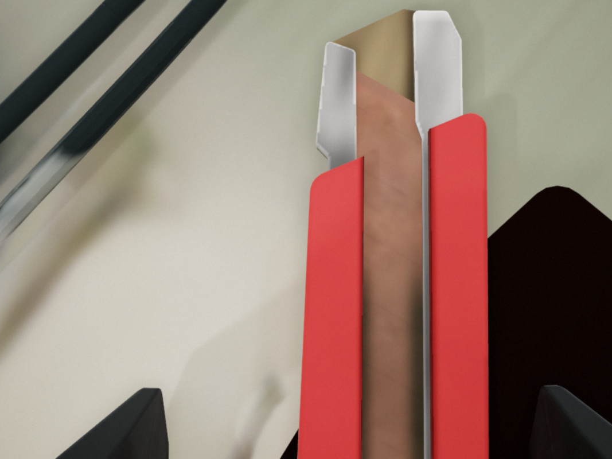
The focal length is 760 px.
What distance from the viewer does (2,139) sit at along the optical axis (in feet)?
0.395

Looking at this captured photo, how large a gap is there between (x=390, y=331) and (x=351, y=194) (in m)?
0.022

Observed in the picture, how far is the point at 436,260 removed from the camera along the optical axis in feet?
0.372

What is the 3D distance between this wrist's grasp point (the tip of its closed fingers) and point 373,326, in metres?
0.015

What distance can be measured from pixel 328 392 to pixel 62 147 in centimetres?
5.6

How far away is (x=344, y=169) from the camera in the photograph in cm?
11.6

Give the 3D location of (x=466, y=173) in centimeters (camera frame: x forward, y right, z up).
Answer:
(11.6, 2.5, 0.9)

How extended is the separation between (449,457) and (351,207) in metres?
0.039

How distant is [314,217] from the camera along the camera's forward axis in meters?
0.115

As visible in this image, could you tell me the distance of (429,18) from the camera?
0.123 m

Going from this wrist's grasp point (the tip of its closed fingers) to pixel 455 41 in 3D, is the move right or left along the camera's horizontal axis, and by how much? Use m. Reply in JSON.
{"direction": "right", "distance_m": 0.018}

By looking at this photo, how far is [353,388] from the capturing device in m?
0.111

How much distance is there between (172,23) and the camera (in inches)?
4.85

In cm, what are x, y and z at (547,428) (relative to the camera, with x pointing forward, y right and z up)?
(10.5, 3.4, -2.8)

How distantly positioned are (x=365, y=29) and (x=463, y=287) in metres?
0.046

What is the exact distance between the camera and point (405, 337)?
0.116 meters

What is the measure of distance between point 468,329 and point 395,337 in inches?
0.45

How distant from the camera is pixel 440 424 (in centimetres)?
10.9

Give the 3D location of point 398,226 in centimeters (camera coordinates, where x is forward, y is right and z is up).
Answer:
(11.9, 1.5, 0.0)

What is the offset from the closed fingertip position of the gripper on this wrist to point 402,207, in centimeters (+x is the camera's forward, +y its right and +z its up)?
(0.5, 0.9, 3.2)
